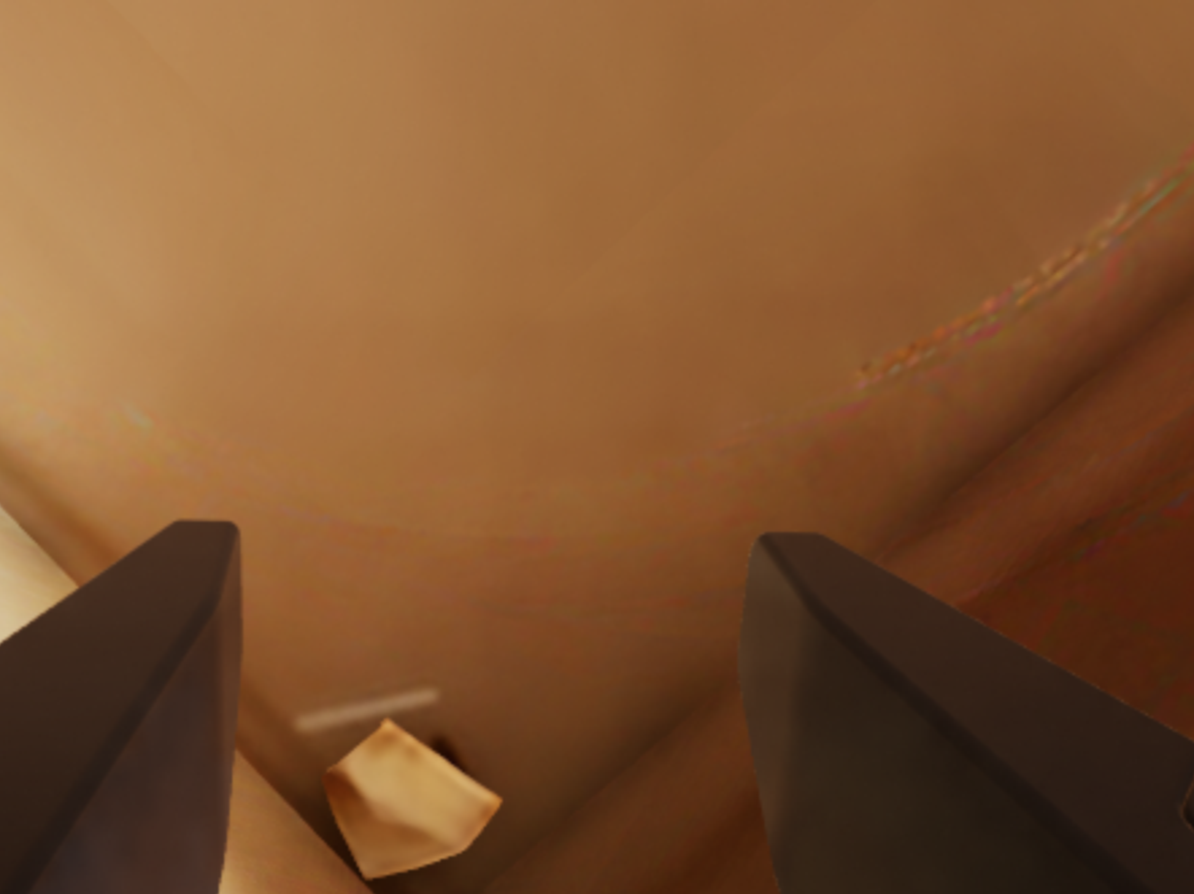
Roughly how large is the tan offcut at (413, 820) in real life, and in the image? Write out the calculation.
Real size ≈ 1.8 cm
Endpoints: (348, 755), (449, 856)
Apparent size = √((449 - 348)² + (856 - 755)²) = 143 px
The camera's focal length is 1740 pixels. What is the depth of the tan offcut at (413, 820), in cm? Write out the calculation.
Distance from the camera = focal length · real size / apparent size = 1740 · 1.8 / 143 = 21.9 cm
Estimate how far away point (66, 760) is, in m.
0.072
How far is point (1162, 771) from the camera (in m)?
0.074
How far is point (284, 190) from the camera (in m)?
0.204
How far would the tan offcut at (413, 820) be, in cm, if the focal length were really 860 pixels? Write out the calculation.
Distance from the camera = focal length · real size / apparent size = 860 · 1.8 / 143 = 10.8 cm
